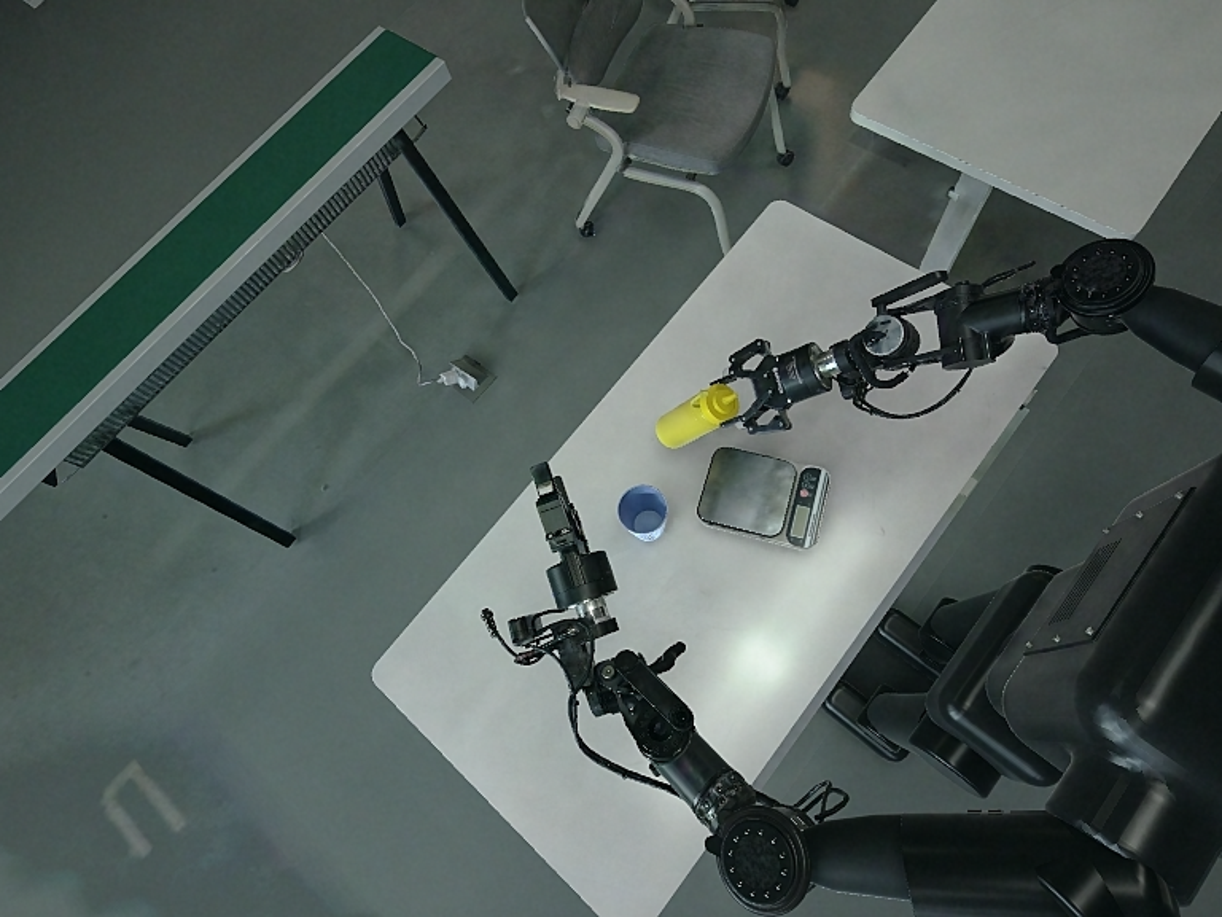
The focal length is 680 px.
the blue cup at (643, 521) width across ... 0.087 m
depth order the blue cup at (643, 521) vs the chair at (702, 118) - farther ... the chair
